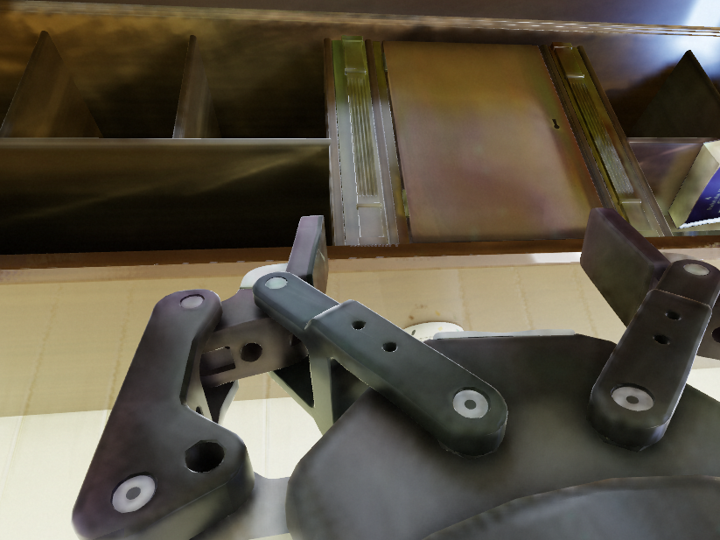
Prompt: What depth would a depth sensor at the camera report for the spot at (604, 282) in inches? Number only.
Response: 5.7

Prompt: Could you tell me how far apart the spot at (586, 310) and the spot at (604, 282) really are in inches? Number only.
Response: 11.0

Prompt: What's the length of the vector from the spot at (199, 199) to the spot at (237, 294) in inches? Number only.
Response: 12.9

Prompt: Looking at this photo, what's the depth of the spot at (662, 140) in inches? Number only.
Response: 15.9

